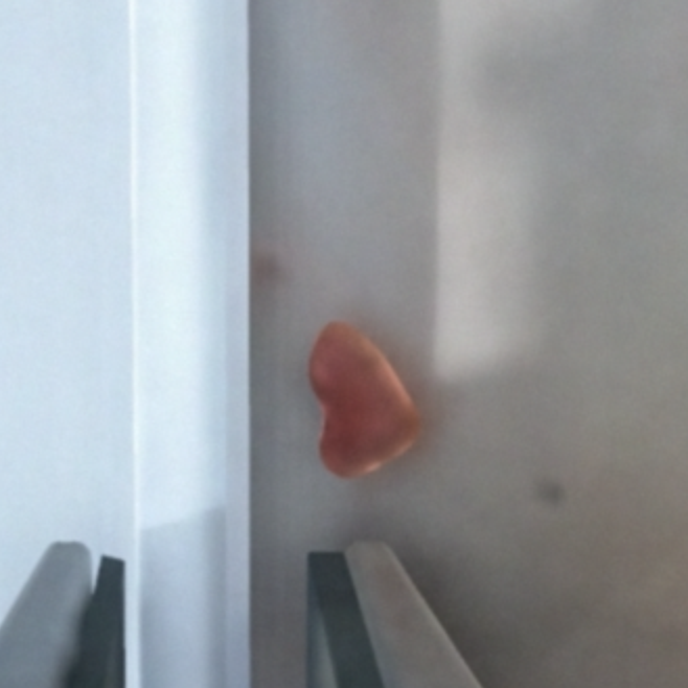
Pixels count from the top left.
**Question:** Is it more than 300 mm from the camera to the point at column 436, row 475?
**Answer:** no

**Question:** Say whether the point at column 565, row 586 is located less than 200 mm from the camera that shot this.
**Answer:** yes

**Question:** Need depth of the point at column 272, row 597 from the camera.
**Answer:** about 171 mm

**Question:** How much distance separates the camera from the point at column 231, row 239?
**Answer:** about 141 mm

